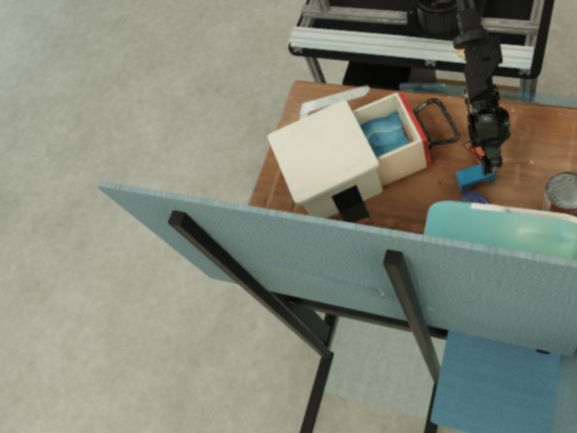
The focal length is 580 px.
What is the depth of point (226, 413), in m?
1.59
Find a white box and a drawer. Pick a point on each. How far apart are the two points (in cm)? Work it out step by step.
White box: at (318, 149), depth ≈ 97.8 cm
Drawer: at (419, 153), depth ≈ 99.4 cm
Gap in the image plane ≈ 17.1 cm
Depth gap = 99.4 − 97.8 = 1.6 cm
Straight-line distance = √(gap in the image plane² + depth gap²) = √(17.1² + 1.6²) = 17.2 cm
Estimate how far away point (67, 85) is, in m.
2.28
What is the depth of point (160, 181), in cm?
198.5
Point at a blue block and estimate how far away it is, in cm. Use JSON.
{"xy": [464, 179], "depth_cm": 98.1}
